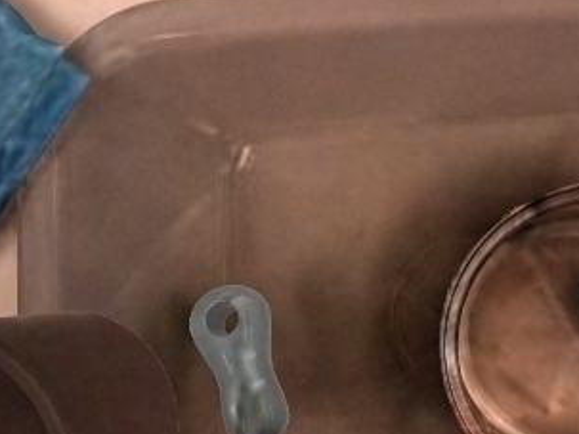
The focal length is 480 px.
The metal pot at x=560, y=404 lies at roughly 15.9 centimeters from the camera.
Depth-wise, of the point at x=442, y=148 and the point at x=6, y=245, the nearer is the point at x=6, y=245.
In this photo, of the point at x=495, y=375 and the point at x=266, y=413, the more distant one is the point at x=495, y=375.
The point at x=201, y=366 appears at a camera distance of 17.3 centimeters.
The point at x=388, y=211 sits 18.1 centimeters from the camera.
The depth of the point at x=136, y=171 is 15.7 centimeters.
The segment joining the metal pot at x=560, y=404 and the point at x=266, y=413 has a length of 10.8 centimeters.
